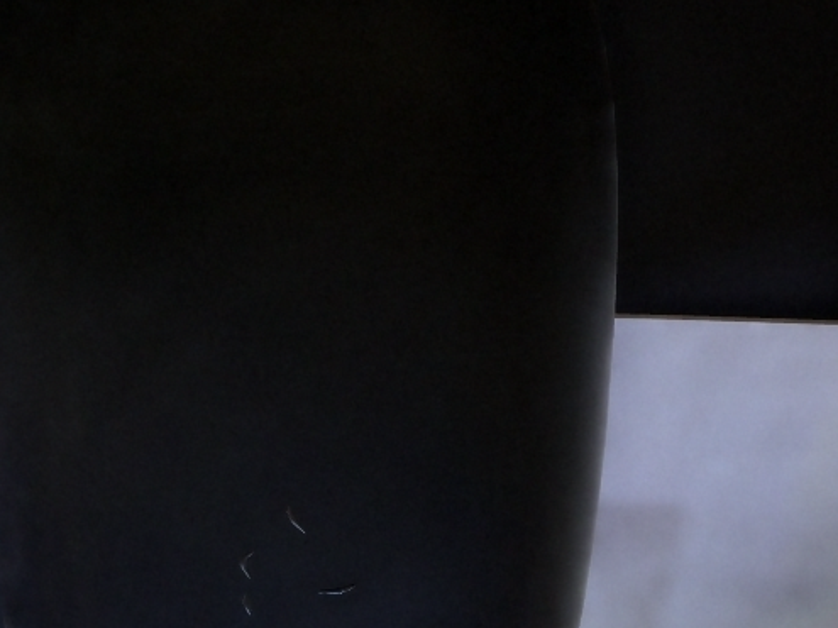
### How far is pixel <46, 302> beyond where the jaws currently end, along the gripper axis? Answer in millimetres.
8

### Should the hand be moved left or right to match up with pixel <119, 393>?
left

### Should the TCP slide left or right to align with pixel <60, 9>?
left

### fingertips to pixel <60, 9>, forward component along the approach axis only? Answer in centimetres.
1.6

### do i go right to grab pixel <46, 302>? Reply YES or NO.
NO

